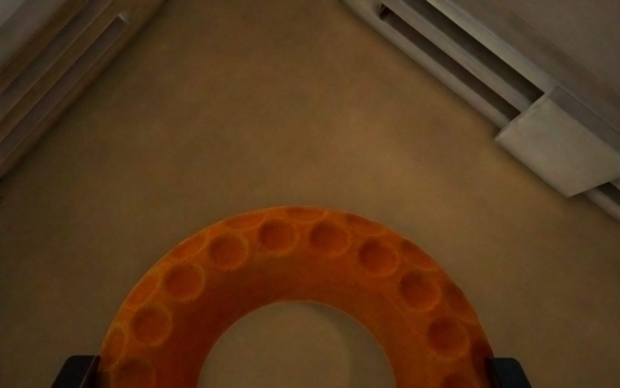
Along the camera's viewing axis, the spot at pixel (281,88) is 242 millimeters out.
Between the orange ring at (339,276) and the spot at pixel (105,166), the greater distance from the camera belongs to the spot at pixel (105,166).
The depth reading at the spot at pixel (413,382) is 150 millimeters.
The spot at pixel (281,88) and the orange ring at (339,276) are 101 millimeters apart.
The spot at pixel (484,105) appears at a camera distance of 237 millimeters.
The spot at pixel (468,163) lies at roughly 241 millimeters from the camera.
